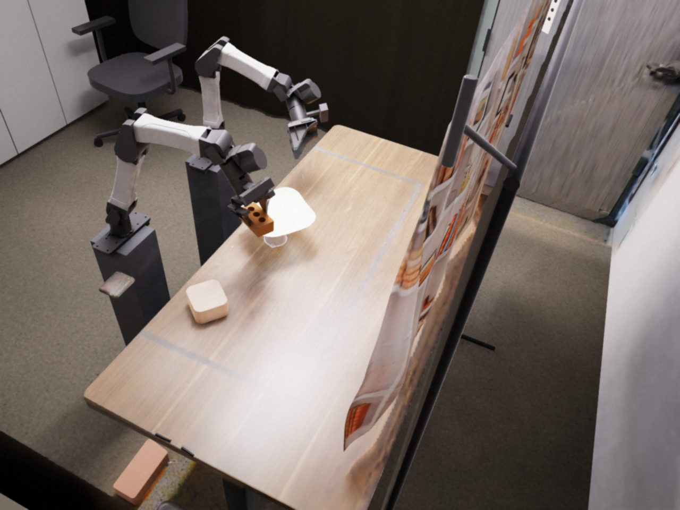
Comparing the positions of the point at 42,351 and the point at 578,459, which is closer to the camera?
the point at 578,459

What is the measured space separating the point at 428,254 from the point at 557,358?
1860 mm

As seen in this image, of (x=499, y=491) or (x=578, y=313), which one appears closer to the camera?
(x=499, y=491)

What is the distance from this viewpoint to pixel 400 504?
204.6 cm

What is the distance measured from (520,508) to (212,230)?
163.7 centimetres

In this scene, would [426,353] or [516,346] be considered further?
[516,346]

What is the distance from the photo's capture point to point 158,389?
1351 millimetres

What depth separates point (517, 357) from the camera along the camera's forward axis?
257.9 centimetres

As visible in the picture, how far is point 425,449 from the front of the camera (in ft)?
7.259

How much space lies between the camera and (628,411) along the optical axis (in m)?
2.069

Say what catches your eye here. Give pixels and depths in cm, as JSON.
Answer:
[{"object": "pale box", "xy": [206, 303], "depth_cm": 149.0}, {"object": "salmon pink block", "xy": [130, 486], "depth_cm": 196.0}]

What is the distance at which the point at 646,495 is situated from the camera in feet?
5.537

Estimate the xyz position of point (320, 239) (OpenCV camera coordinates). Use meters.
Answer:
(-0.066, -0.050, 1.785)

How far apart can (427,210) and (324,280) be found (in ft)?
3.058

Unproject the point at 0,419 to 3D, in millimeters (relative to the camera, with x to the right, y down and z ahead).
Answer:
(-1363, 660, 2163)

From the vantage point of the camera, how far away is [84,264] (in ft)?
9.133

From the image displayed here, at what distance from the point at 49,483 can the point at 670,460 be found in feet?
6.966

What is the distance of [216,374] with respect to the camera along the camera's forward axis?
1.394 meters
